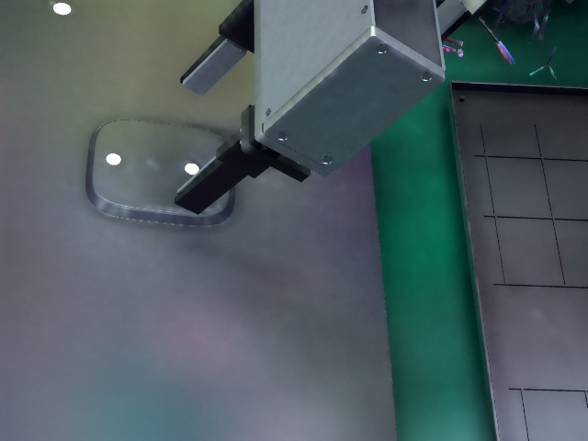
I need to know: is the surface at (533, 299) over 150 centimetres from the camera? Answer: no
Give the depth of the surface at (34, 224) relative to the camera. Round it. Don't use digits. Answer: sixty-seven centimetres
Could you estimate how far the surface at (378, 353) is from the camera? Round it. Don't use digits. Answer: sixty-seven centimetres
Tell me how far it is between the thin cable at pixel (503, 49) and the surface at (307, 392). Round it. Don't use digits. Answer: thirty-one centimetres
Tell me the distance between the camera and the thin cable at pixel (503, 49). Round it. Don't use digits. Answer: eighty-three centimetres
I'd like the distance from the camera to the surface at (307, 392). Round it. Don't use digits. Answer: sixty-four centimetres
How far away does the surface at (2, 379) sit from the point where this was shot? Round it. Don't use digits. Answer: sixty-one centimetres
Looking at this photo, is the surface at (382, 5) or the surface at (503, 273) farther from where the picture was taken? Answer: the surface at (503, 273)
